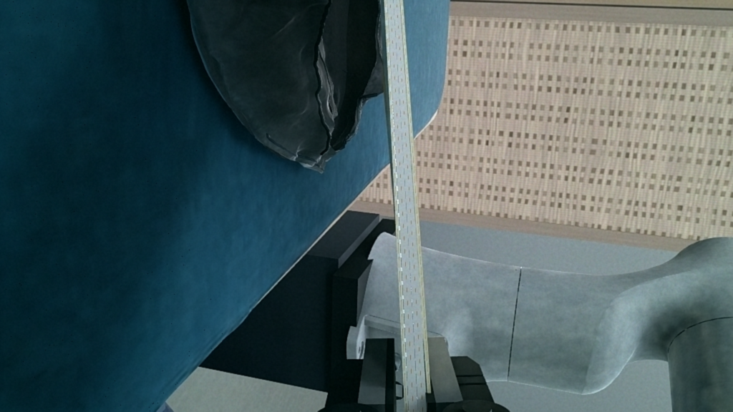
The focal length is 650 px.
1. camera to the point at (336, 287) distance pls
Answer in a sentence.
The estimated depth of the point at (336, 287) from the camera is 22.5 inches.
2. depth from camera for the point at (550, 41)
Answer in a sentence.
The distance from the camera to the point at (550, 41) is 51.3 inches.
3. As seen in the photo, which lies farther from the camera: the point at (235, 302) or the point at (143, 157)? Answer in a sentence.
In this photo, of the point at (235, 302) and the point at (143, 157), the more distant one is the point at (235, 302).
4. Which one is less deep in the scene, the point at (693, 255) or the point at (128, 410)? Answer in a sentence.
Between the point at (693, 255) and the point at (128, 410), the one closer to the camera is the point at (128, 410).
